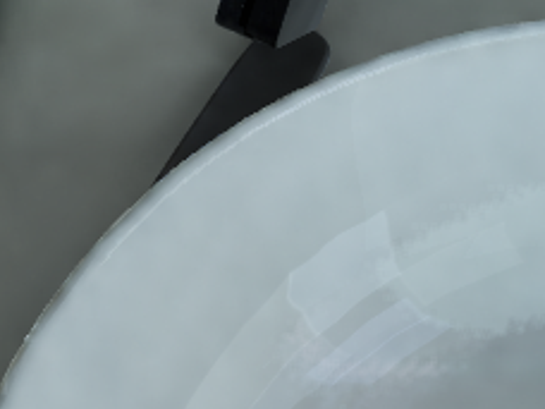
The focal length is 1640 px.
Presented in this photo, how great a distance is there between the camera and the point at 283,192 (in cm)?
22.1

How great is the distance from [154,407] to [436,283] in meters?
0.048

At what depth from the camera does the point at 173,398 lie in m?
0.217

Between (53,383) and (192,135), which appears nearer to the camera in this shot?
(53,383)

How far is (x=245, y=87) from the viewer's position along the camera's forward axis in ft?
0.922

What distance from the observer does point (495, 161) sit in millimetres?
235

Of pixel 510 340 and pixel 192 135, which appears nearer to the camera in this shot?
pixel 510 340

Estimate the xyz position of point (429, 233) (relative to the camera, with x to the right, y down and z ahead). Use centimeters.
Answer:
(2.2, 0.4, 23.6)

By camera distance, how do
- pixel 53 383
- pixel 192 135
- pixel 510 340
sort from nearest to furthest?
pixel 53 383 → pixel 510 340 → pixel 192 135

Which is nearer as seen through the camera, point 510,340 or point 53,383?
point 53,383

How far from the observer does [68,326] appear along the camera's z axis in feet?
0.645

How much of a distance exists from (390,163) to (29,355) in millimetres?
63

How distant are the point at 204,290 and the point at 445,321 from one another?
0.132ft

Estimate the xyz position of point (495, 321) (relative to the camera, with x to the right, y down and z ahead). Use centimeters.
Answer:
(3.2, 1.7, 24.0)

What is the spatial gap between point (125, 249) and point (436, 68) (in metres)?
0.051

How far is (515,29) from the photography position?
22.3 centimetres

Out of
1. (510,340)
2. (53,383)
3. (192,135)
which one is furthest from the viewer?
(192,135)

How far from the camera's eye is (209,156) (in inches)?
8.23

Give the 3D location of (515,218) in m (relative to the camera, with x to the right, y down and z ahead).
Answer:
(0.035, 0.002, 0.239)

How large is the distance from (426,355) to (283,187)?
0.036 metres

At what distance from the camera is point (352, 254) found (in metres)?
0.232

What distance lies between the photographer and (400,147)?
228 mm
